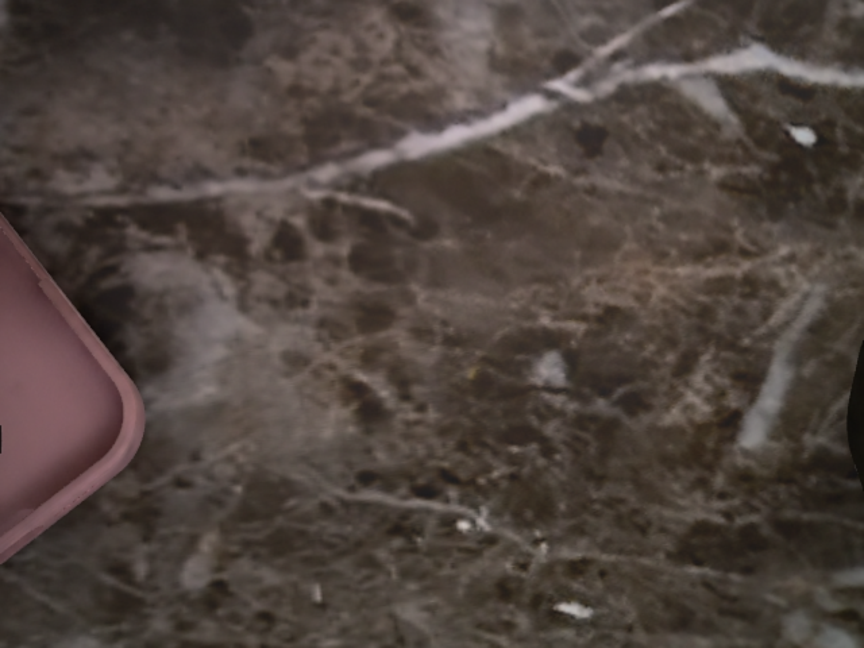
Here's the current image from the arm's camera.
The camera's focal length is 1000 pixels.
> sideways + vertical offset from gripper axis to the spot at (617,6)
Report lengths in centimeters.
right by 5 cm, up by 2 cm
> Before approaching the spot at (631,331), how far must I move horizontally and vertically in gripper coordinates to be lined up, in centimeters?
right by 5 cm, down by 4 cm
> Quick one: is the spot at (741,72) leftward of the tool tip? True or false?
false
